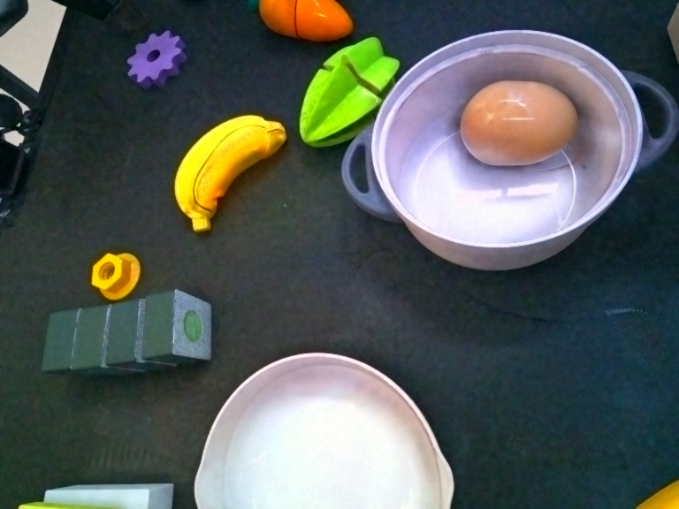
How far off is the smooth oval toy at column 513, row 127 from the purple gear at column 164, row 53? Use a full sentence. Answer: The distance separating the purple gear at column 164, row 53 and the smooth oval toy at column 513, row 127 is roughly 29.6 cm.
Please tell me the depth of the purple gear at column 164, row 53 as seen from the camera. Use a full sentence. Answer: Along the camera's viewing axis, the purple gear at column 164, row 53 is 36.2 cm out.
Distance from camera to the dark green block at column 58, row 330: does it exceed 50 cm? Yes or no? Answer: No
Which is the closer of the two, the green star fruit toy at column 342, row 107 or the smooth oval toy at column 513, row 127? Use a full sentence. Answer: The green star fruit toy at column 342, row 107 and the smooth oval toy at column 513, row 127 differ in depth, and the closer of them is the smooth oval toy.
